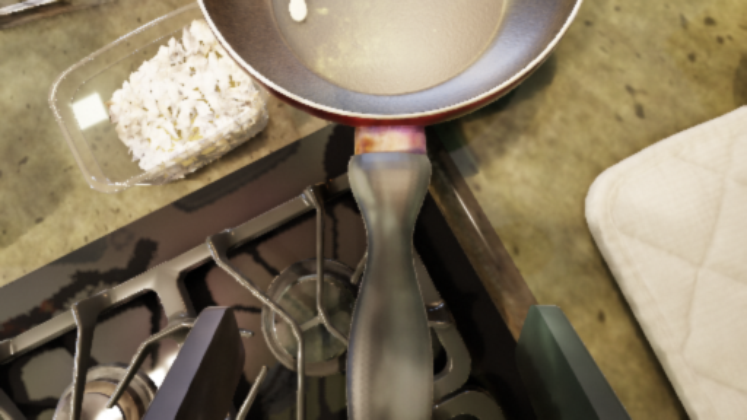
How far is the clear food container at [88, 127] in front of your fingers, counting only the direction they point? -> 26 cm.
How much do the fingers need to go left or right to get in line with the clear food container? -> Looks like 28 cm left.
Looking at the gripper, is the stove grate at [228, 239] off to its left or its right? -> The stove grate at [228, 239]? left.
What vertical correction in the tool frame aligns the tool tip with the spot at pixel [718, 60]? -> You need 4 cm up.
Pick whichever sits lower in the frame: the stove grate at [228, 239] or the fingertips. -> The fingertips are lower in the frame.
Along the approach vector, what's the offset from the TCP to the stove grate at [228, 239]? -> 20 cm ahead.
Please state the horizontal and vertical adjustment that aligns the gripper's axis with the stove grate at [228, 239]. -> Go 14 cm left and 12 cm down.
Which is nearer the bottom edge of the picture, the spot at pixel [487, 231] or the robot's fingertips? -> The robot's fingertips are nearer the bottom of the picture than the spot at pixel [487, 231].
